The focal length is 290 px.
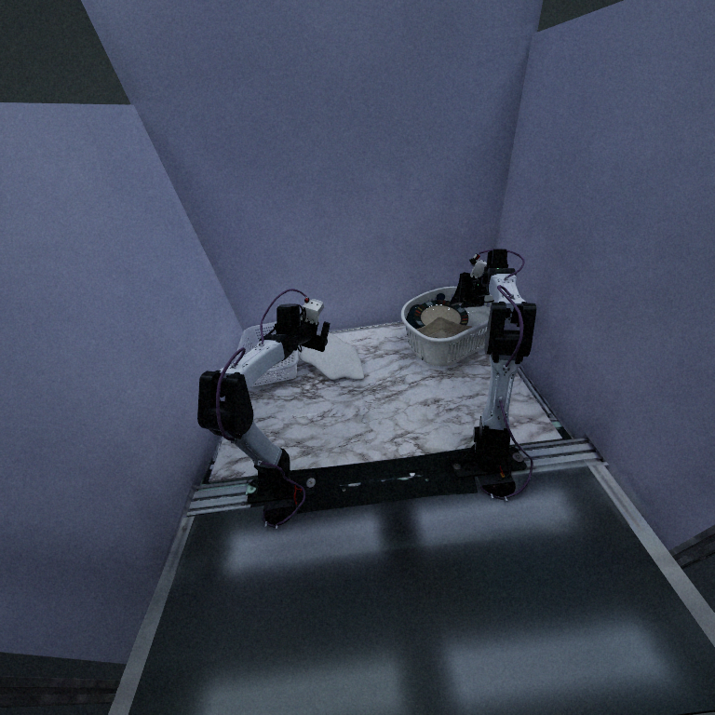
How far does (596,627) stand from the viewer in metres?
0.574

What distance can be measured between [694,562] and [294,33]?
163.1 cm

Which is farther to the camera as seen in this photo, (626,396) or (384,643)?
(626,396)

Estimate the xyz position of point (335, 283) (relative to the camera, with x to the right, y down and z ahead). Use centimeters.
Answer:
(-9.9, -33.6, 132.1)

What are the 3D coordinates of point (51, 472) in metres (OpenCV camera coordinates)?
(-0.569, 0.214, 0.542)

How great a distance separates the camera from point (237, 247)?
119.7 centimetres

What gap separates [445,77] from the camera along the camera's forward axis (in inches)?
35.31

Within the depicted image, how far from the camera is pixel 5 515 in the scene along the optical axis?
47.0cm

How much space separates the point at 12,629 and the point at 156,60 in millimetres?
1350

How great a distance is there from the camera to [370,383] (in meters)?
1.158

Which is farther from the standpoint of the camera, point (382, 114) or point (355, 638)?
point (382, 114)

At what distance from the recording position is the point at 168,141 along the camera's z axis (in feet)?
3.177

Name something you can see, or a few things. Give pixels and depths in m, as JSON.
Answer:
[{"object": "white laundry basket", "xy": [438, 357], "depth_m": 1.130}]

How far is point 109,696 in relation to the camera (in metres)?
0.577

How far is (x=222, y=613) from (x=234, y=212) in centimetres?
123.5

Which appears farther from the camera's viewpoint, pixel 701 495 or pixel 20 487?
pixel 701 495

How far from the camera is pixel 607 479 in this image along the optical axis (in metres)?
0.774

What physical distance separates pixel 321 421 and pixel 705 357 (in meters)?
0.955
